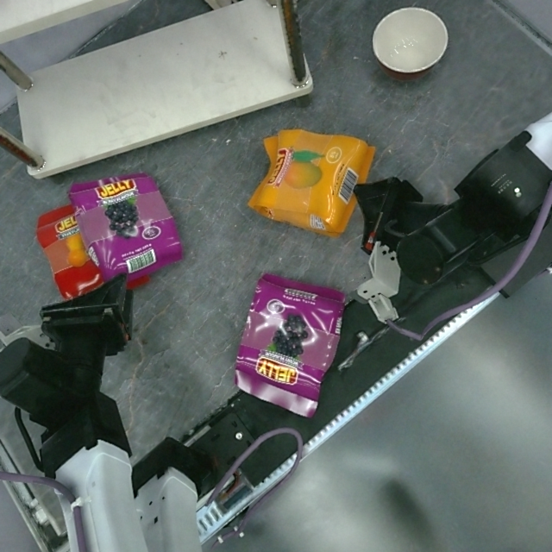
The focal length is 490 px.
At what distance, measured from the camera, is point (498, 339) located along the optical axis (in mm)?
730

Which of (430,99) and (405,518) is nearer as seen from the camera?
(405,518)

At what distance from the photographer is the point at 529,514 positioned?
676 mm

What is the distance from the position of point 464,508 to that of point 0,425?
0.74 meters

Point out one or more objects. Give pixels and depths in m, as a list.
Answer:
- purple candy bag (278, 321): 0.731 m
- round bowl (402, 36): 0.840 m
- orange candy bag (300, 182): 0.708 m

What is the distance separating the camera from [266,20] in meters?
0.83

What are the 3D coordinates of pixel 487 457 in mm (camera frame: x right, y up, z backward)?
(300, -257, -699)

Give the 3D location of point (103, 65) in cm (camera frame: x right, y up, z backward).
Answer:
(-30.1, 36.6, -86.1)

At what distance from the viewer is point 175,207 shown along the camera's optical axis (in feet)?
2.81

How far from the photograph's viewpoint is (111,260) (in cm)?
76.5

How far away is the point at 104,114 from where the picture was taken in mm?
839

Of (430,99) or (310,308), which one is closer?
(310,308)

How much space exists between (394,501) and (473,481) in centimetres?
11.3

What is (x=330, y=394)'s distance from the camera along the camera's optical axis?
75.0 centimetres

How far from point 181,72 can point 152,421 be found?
57.7cm

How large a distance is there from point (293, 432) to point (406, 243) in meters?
0.30

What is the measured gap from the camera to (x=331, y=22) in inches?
34.91

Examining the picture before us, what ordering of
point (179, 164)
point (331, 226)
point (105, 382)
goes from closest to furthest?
point (331, 226)
point (105, 382)
point (179, 164)
